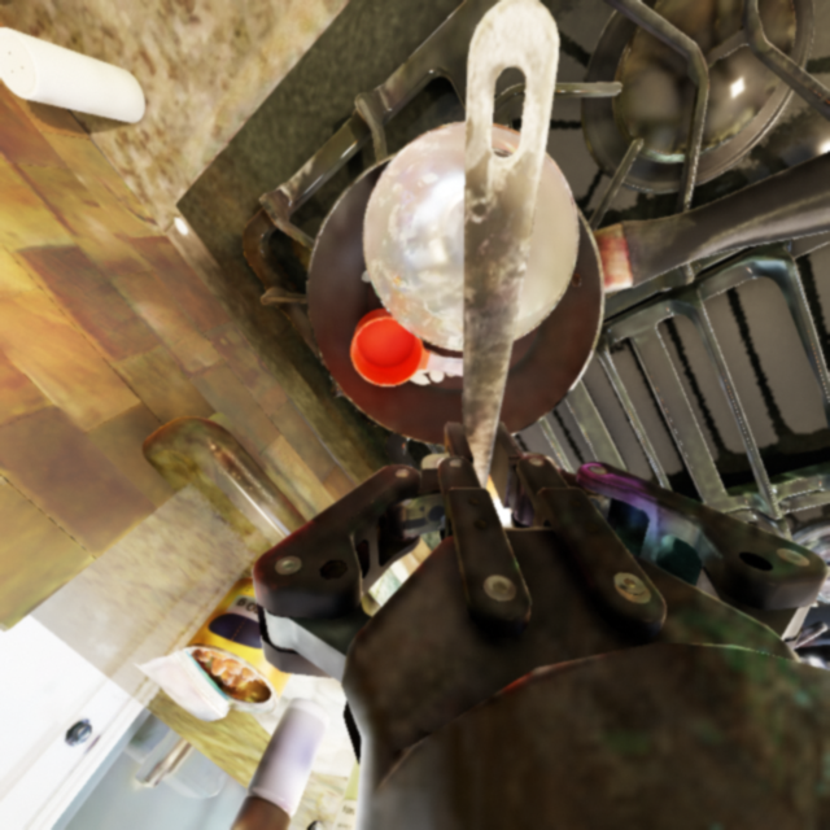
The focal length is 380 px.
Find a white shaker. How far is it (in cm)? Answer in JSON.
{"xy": [20, 52], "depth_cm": 26.1}
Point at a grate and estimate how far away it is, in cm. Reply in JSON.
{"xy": [680, 420], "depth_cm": 32.0}
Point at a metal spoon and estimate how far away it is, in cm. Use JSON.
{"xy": [493, 272], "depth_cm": 12.2}
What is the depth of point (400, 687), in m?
0.061
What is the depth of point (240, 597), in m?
0.309
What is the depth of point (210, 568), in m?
0.339
